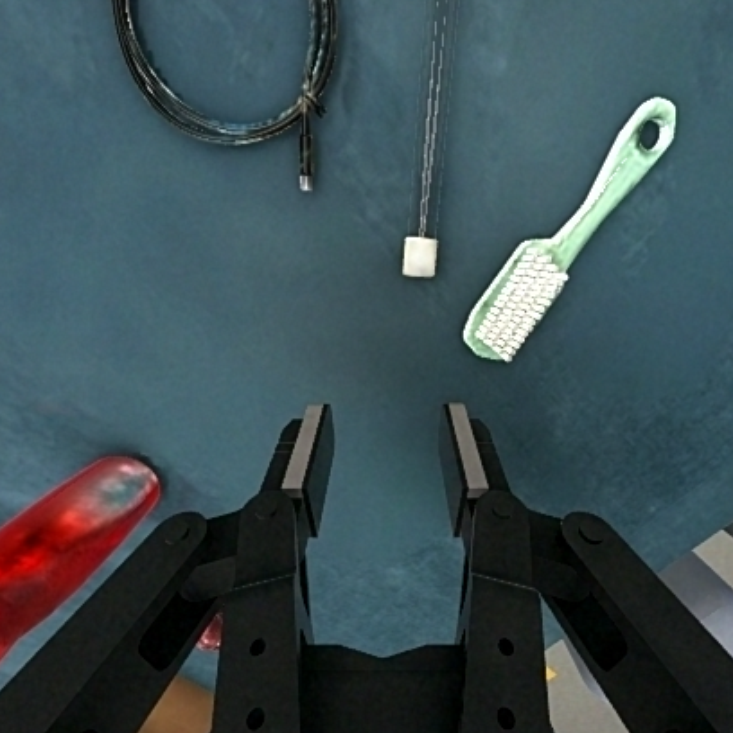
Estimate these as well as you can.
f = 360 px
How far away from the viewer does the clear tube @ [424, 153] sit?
195 mm.

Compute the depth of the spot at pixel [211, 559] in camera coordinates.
81 mm.

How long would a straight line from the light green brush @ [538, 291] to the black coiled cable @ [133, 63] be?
238 mm.

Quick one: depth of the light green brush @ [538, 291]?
211 mm.

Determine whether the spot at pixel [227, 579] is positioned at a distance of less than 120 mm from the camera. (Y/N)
Y.

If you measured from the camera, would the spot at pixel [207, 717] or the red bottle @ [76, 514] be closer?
The red bottle @ [76, 514].

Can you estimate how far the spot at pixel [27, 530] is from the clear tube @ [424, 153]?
279 mm.

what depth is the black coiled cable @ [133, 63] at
196 mm.

